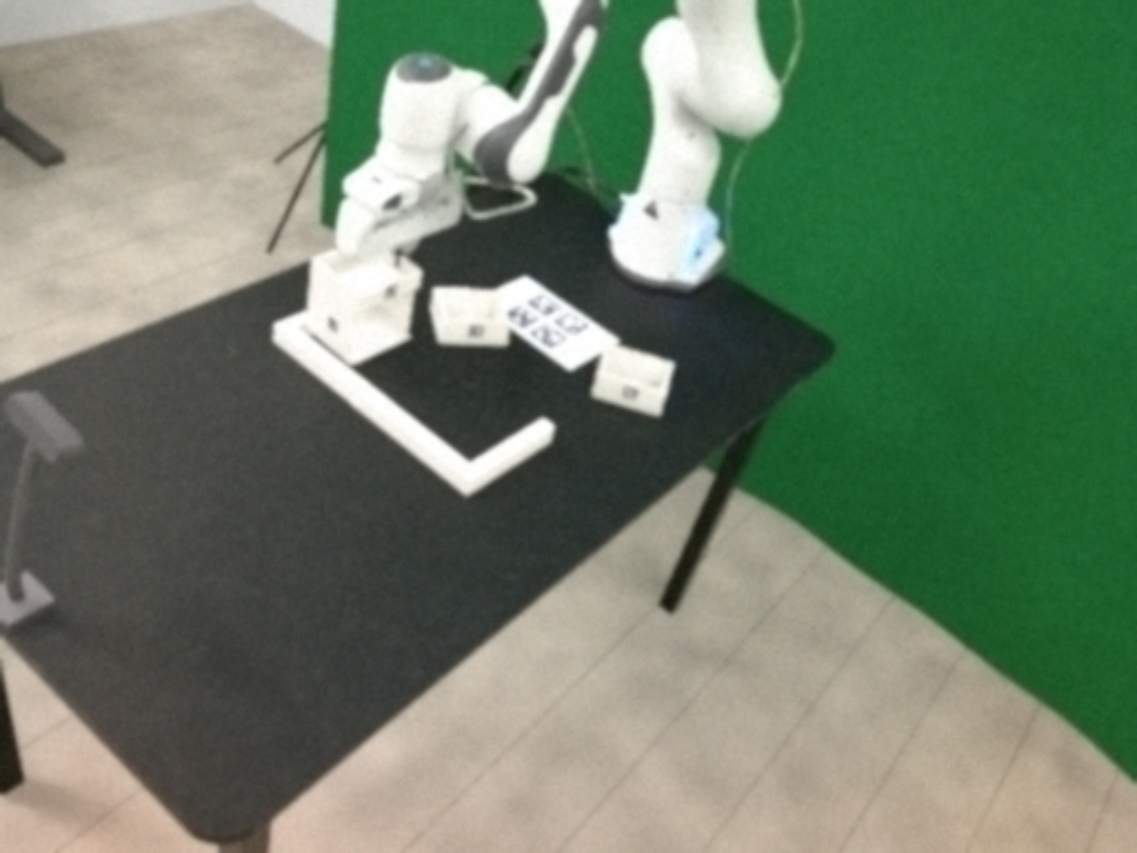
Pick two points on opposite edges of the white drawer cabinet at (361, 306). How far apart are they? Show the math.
Physical span ≈ 14.4 cm
Edge pixels: (308, 302), (410, 311)
Span in pixels = sqrt((410 - 308)^2 + (311 - 302)^2) = 102 px
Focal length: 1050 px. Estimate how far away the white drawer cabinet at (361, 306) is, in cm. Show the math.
Distance from the camera = focal length * physical span / span in pixels = 1050 * 14.4 / 102 = 148.2 cm
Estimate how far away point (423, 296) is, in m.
1.673
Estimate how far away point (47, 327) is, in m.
2.502
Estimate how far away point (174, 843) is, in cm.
168.2
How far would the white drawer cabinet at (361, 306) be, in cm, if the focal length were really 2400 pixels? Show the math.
Distance from the camera = focal length * physical span / span in pixels = 2400 * 14.4 / 102 = 338.8 cm
